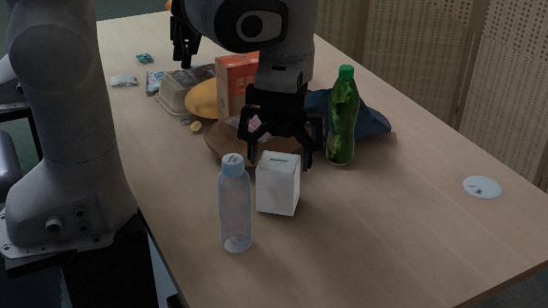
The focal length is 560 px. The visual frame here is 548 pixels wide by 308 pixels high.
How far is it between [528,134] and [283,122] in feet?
4.691

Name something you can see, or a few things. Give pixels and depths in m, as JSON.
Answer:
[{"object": "clear water bottle", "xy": [230, 239], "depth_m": 0.885}, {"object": "white box", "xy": [272, 169], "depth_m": 0.942}, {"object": "green bottle", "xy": [343, 98], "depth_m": 1.023}]

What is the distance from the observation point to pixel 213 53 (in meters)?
1.556

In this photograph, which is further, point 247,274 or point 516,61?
point 516,61

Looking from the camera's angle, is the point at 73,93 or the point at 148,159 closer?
the point at 73,93

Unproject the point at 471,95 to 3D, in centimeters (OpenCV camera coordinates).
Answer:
(80.9, -23.9, 224.6)

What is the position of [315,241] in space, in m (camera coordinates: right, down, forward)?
(0.069, 0.146, 0.931)

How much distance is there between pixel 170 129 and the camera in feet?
4.009

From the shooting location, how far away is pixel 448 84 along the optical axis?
230.4 cm

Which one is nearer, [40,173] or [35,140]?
[40,173]

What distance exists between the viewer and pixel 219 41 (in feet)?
2.585

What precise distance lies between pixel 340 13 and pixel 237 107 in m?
1.256

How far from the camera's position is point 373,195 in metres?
1.033

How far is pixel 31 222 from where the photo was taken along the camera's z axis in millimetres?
872

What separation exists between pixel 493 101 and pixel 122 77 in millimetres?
1436

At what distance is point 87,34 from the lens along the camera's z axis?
71.3 centimetres

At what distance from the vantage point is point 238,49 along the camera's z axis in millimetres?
795

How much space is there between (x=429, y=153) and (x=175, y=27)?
0.668m
